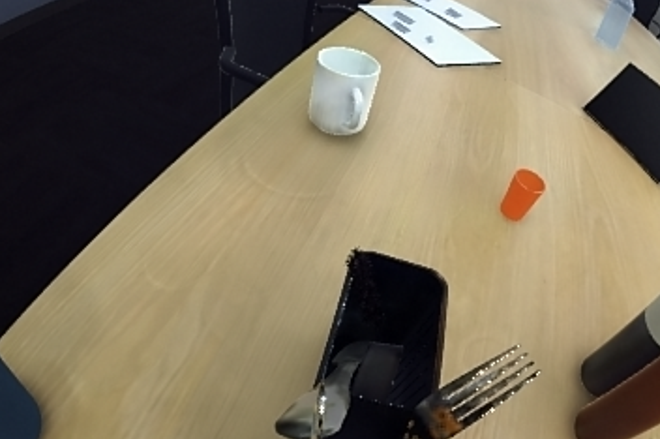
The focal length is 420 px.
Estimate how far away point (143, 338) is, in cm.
28.1
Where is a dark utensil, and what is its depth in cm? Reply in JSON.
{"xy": [435, 411], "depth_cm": 16.5}
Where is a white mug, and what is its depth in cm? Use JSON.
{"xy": [349, 92], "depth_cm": 47.6}
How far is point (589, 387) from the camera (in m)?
0.292
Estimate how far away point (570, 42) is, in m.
1.181
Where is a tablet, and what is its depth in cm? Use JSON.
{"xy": [653, 141], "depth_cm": 63.2}
